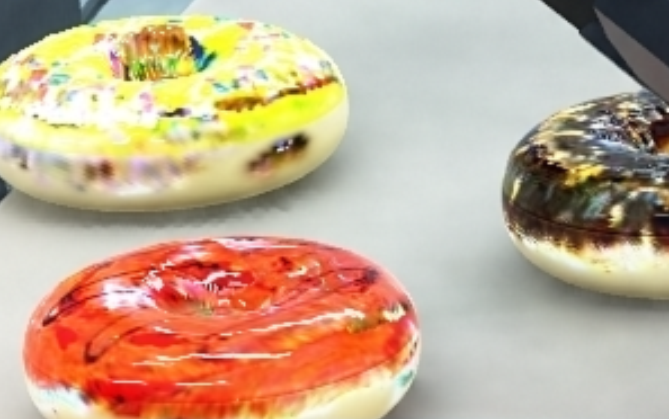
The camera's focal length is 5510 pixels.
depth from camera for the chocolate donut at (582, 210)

About 4.4 ft.

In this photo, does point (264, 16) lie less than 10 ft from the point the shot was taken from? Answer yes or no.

Yes.

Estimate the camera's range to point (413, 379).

About 4.3 ft.

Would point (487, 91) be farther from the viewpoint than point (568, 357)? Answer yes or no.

Yes.

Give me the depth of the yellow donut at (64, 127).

About 4.7 ft.

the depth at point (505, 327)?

About 4.4 ft.

